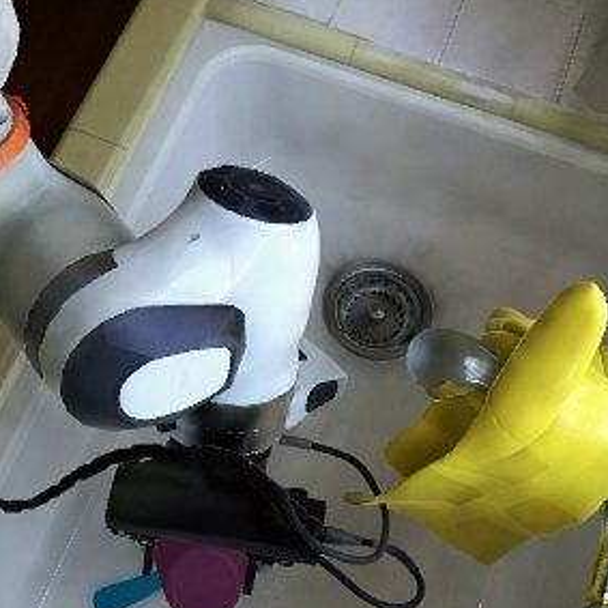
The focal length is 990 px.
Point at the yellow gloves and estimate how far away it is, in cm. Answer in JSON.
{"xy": [551, 456], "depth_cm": 55.4}
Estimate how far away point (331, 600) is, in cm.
86.3
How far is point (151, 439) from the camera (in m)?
0.919
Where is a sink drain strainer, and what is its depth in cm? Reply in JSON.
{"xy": [372, 319], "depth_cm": 100.3}
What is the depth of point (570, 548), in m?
0.827
